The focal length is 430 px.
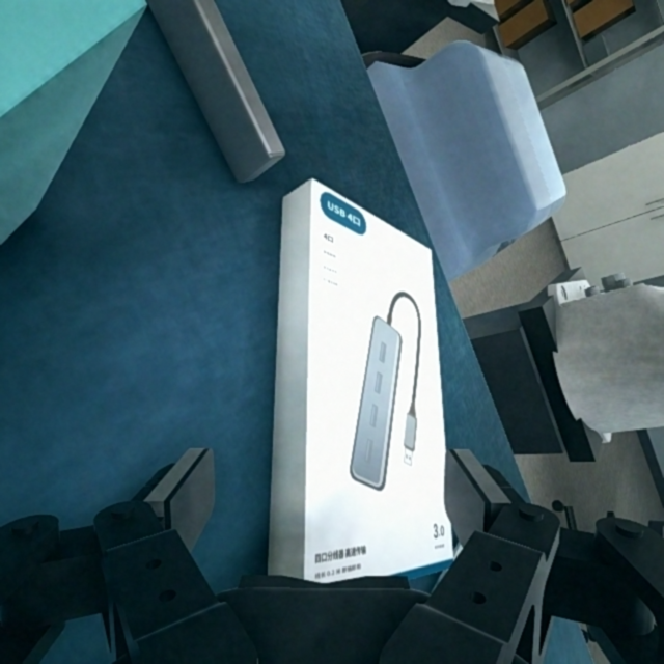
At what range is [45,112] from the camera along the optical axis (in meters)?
0.076

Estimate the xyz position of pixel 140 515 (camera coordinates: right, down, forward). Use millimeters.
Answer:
(-43, 41, 98)

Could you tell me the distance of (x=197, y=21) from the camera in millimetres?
186

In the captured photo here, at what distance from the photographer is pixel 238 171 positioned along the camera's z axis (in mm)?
209

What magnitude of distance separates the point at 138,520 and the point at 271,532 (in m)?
0.101

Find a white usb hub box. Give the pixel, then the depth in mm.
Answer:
[351,285], 225 mm

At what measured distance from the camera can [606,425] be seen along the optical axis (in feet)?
1.477

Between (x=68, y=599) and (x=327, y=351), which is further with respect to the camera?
(x=327, y=351)

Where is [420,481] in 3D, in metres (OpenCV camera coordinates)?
(0.047, 0.080, 0.231)

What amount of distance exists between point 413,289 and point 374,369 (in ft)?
0.226

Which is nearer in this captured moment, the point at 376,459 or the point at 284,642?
the point at 284,642

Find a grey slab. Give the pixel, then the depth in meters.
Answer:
(229, 113), 0.197 meters

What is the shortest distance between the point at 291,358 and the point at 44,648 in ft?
0.428

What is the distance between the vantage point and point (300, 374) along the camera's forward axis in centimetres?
19.4

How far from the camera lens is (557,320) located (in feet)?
1.476

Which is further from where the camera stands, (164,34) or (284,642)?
(164,34)

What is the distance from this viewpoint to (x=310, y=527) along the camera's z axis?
174 mm

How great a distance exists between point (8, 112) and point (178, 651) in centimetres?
7.6

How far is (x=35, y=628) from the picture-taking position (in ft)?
0.299
